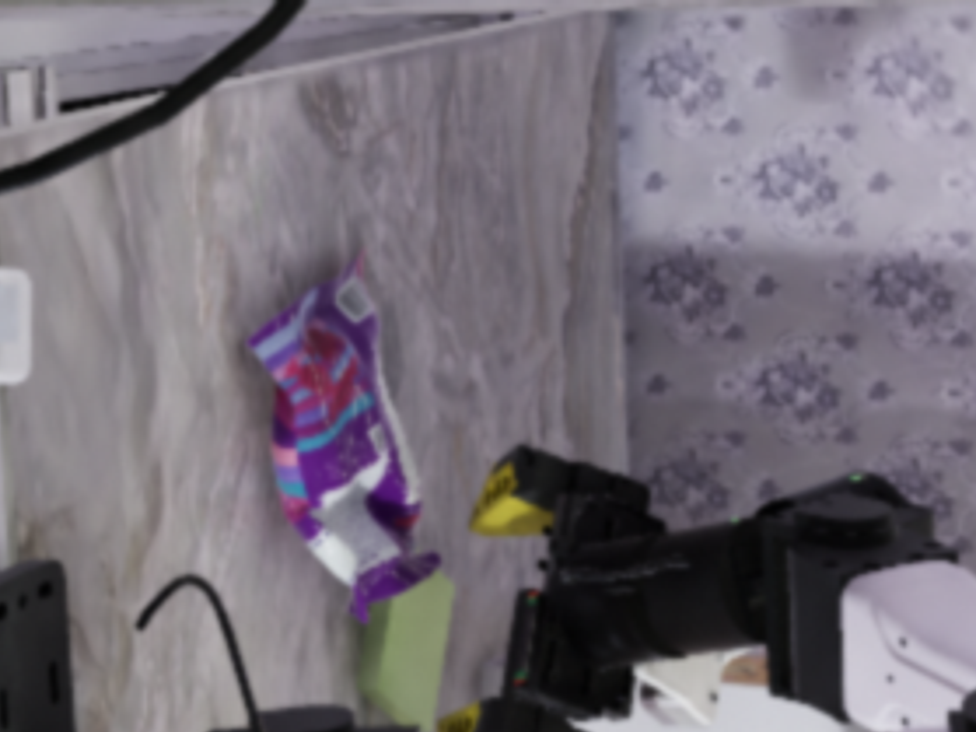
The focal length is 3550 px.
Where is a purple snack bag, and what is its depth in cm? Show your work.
Pixel: (302, 348)
Edges: (303, 294), (378, 602)
Size in the image = √((378 - 303)² + (602 - 294)²) = 317 px
True size ≈ 14.4 cm
Distance = focal length · true size / size in the image = 3550 · 14.4 / 317 = 161.3 cm
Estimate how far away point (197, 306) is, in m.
1.476
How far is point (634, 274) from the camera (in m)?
2.006
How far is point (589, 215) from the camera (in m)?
1.935
